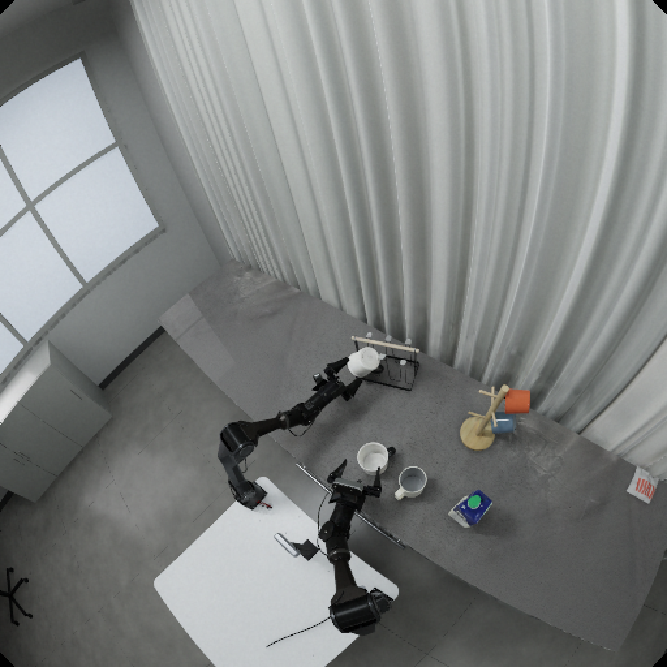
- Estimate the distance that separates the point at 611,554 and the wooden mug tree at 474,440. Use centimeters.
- It's about 68.2 centimetres.
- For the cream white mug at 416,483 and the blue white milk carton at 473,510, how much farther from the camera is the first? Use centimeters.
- Depth difference is 24.9 centimetres.
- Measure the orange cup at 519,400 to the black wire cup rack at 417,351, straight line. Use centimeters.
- Approximately 40.0 centimetres.
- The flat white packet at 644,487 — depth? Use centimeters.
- It's 63.5 centimetres away.
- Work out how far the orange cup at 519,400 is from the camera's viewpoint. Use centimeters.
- I'd estimate 72.8 centimetres.
